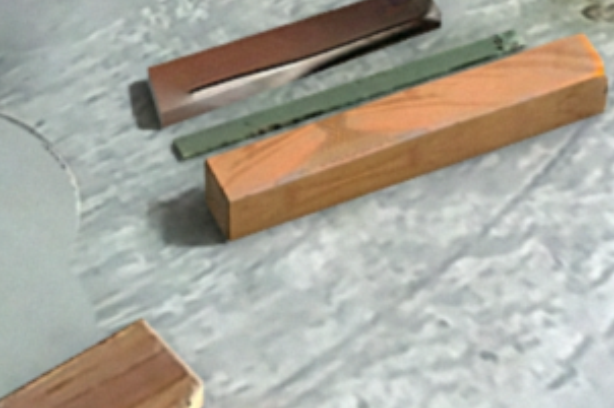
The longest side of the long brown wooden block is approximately 1.0 ft.
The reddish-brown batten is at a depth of 7.6 ft.
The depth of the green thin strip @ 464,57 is 7.7 ft.
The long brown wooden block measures 0.2 ft across.
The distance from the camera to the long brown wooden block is 7.2 ft.
